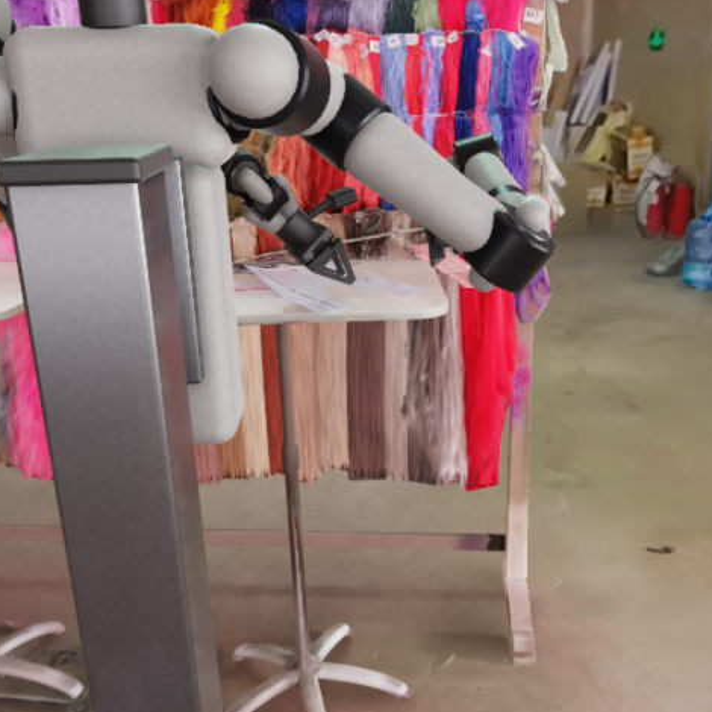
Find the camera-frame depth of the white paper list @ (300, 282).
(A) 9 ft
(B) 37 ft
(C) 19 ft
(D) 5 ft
D
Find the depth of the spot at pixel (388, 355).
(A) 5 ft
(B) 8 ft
A
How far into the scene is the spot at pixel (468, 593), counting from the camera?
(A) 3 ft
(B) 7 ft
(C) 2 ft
B
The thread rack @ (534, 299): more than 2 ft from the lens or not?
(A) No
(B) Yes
B
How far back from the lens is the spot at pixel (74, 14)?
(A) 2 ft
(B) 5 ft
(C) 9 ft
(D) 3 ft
B
